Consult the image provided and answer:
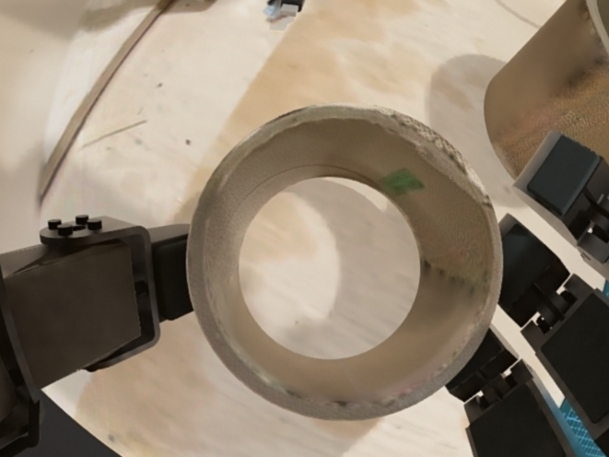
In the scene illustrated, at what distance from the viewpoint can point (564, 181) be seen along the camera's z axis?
7.7 centimetres

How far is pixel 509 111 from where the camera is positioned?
143 millimetres

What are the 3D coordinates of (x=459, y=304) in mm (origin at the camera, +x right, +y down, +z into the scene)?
(48, 24, 95)

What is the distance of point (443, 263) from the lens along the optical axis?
0.376 feet

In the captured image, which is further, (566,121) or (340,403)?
(566,121)

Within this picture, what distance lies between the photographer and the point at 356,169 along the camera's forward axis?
129 millimetres

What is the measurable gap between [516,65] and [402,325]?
0.461 ft

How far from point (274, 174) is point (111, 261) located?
0.208ft

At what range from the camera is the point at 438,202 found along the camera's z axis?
0.11m

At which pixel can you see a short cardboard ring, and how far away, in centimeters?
(457, 266), 10.4 centimeters

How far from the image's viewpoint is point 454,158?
0.289ft

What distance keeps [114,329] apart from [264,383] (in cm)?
4.0

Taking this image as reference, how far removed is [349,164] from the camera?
0.13 m

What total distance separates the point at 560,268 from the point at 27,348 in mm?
141

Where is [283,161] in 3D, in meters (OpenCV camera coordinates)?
(-0.007, -0.022, 0.109)

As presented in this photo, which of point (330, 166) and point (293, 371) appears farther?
point (330, 166)

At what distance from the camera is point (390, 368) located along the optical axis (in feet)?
0.33

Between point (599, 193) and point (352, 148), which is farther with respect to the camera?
point (352, 148)
